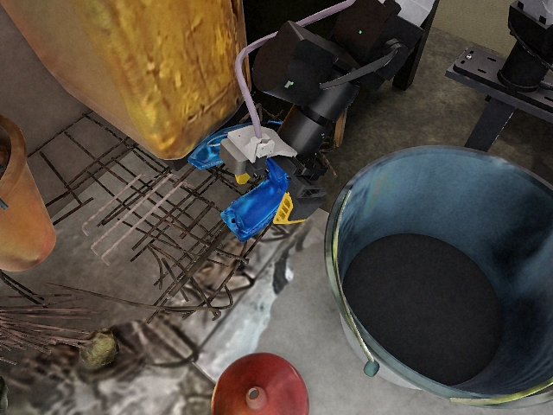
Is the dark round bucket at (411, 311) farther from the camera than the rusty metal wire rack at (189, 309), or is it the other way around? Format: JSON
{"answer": "dark round bucket"}
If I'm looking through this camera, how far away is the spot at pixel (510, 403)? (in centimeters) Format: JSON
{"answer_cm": 38.6}
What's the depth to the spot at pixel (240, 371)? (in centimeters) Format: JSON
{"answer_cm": 59.1}
